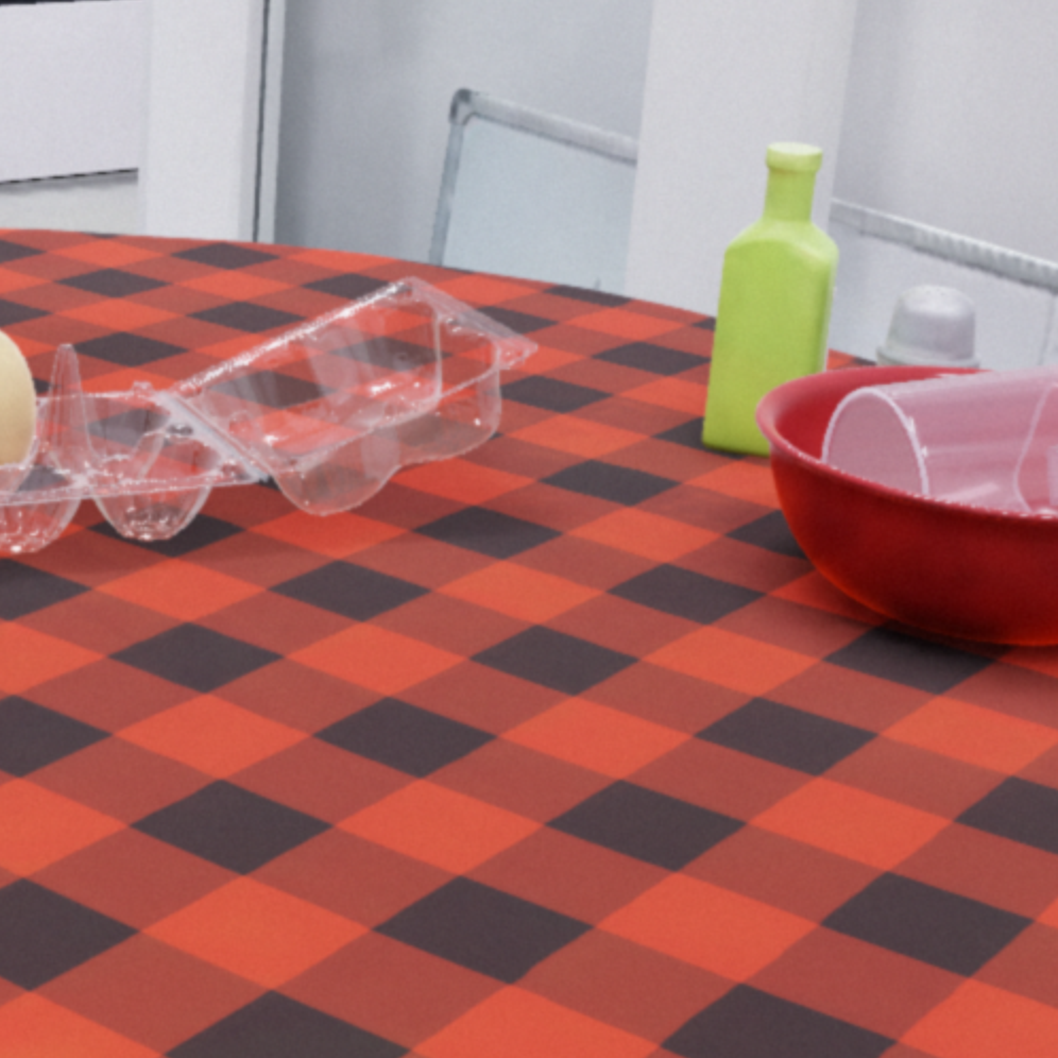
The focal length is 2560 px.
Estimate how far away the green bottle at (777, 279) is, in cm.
97.7
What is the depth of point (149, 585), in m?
0.843
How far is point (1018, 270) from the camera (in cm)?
191.0
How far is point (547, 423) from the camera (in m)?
1.026
